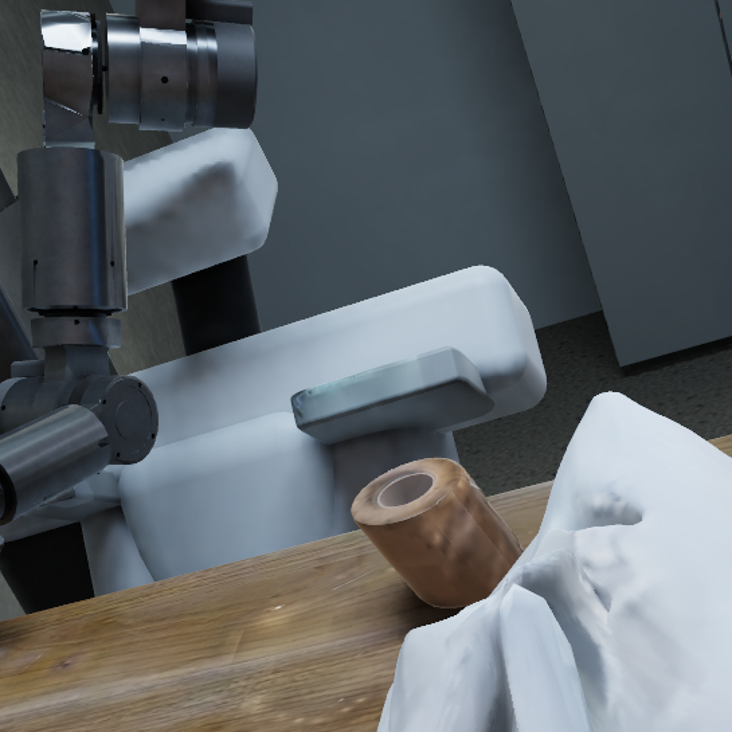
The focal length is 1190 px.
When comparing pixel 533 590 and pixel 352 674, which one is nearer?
pixel 533 590

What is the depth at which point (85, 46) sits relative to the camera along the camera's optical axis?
839 millimetres

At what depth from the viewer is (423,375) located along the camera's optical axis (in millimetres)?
864

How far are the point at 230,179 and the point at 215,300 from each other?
115 millimetres

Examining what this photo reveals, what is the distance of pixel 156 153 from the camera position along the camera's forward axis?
1044 millimetres

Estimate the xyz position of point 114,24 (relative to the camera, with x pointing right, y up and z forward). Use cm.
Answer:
(-17.2, 23.4, 85.0)

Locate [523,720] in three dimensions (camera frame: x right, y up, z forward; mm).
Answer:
(45, -102, 334)

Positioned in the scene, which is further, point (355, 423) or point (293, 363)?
point (293, 363)

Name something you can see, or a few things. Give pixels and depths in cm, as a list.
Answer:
- tape roll [449,535]: 52.9 cm

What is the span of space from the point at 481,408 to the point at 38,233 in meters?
0.369

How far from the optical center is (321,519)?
3.129 ft

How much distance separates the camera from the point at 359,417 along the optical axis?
89.5 centimetres

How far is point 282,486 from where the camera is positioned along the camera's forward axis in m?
0.955

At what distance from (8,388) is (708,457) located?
0.580 metres

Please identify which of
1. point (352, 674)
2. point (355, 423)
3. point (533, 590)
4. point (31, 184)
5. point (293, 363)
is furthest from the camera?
point (293, 363)

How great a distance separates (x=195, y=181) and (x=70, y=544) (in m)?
0.354

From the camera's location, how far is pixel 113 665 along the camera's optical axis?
2.036 feet

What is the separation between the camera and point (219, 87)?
863 millimetres
